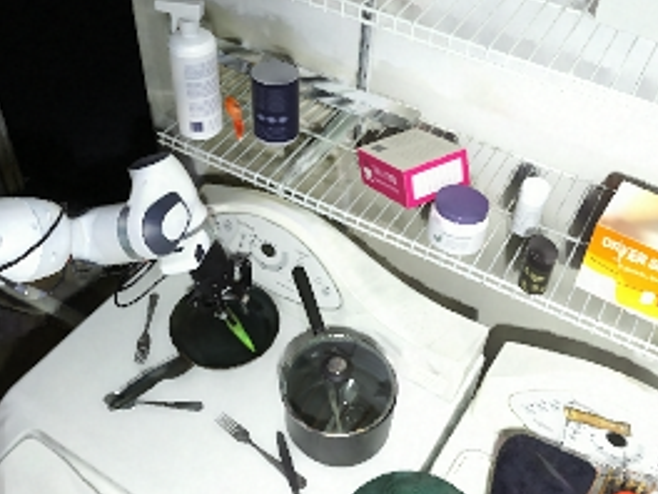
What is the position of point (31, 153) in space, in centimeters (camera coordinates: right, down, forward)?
(-109.8, -34.8, 286.1)

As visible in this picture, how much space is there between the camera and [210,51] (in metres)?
1.26

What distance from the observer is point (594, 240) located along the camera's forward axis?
109.8 cm

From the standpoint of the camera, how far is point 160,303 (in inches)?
59.67

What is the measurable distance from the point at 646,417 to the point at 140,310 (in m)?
0.92

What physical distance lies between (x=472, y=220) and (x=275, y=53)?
2.090 feet

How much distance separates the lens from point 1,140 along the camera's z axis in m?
2.55

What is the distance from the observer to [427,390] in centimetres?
140.1

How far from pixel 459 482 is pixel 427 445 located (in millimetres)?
86

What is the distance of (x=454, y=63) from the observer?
1354mm

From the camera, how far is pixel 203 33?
4.133 ft

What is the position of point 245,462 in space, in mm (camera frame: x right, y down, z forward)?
(-138, 357, 1304)

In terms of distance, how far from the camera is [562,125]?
1325 millimetres

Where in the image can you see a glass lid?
[335,397]

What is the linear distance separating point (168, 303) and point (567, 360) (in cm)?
75.2
